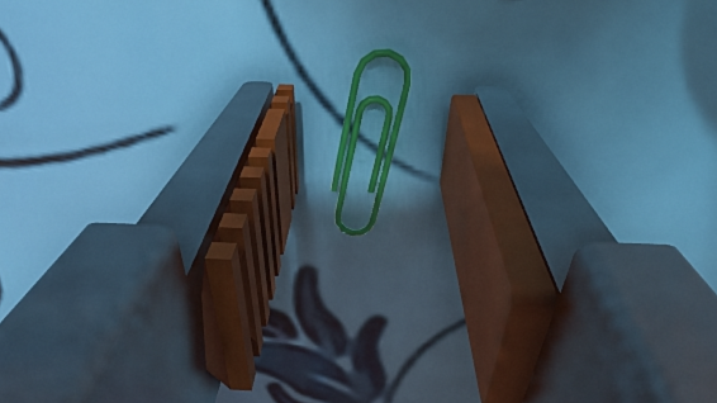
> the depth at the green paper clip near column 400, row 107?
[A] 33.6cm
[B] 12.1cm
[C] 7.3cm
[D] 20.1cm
C
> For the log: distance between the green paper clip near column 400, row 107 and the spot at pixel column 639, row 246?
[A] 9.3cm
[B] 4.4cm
B
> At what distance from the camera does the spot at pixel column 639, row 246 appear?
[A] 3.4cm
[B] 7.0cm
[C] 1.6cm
A
